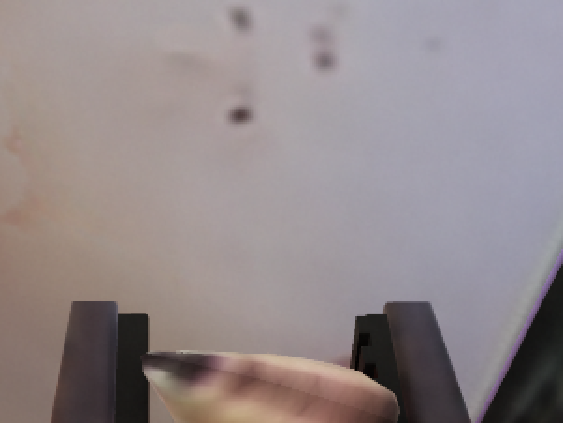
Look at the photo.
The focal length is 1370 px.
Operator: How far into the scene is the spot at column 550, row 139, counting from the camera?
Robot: Maybe 18.0 cm.
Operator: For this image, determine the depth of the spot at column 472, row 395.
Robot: Close to 20.8 cm.
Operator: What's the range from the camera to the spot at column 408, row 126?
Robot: 18.1 cm from the camera.
